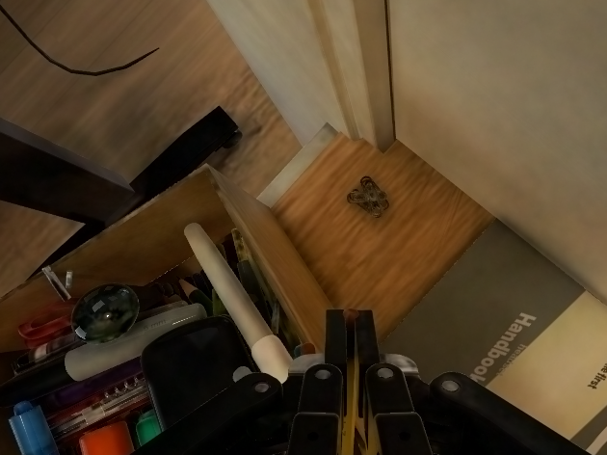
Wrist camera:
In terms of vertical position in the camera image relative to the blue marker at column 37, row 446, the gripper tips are further up.
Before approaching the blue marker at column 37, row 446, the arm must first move 17.0 cm left and 10.2 cm down.
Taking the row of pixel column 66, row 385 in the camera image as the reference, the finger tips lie above it.
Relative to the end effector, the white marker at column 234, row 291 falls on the left.
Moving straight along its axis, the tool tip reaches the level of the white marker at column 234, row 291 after 7.2 cm.
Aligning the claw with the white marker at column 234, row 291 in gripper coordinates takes 6.0 cm left and 2.1 cm down.
